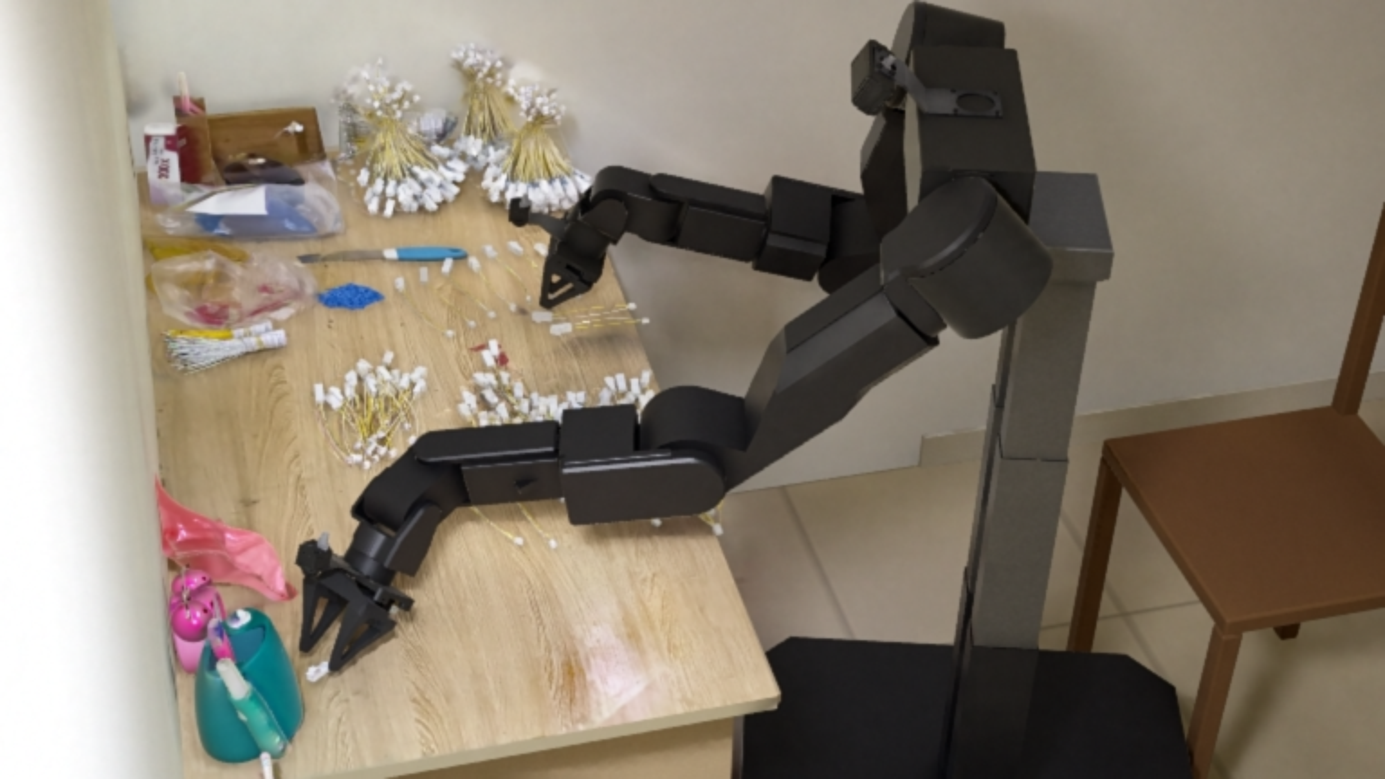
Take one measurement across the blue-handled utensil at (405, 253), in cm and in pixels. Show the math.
True span ≈ 22.2 cm
Opposite edges: (303, 255), (468, 253)
Span in the image = √((468 − 303)² + (255 − 253)²) = 165 px
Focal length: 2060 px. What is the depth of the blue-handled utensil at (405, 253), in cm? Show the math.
Distance = focal length × true span / span in the image = 2060 × 22.2 / 165 = 277.2 cm
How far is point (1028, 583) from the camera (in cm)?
239.0
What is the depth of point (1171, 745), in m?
2.810
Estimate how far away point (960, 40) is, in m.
2.240
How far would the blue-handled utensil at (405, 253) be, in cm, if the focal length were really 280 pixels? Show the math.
Distance = focal length × true span / span in the image = 280 × 22.2 / 165 = 37.7 cm
